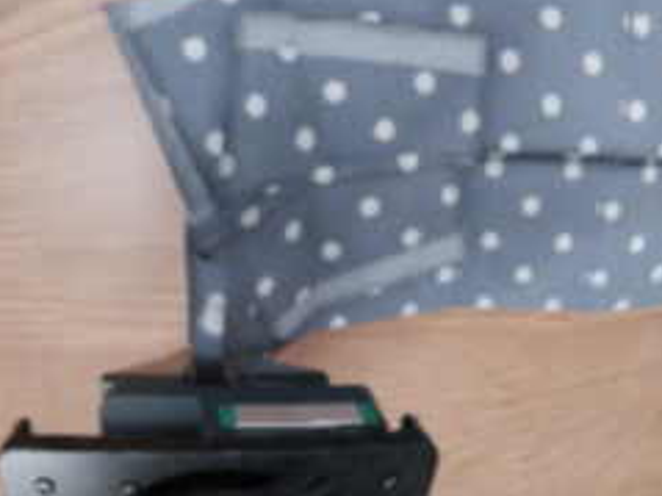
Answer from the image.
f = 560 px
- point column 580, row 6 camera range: 0.20 m.
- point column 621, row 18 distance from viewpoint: 0.20 m.
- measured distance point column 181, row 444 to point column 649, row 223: 0.23 m.
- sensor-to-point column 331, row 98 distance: 0.21 m.
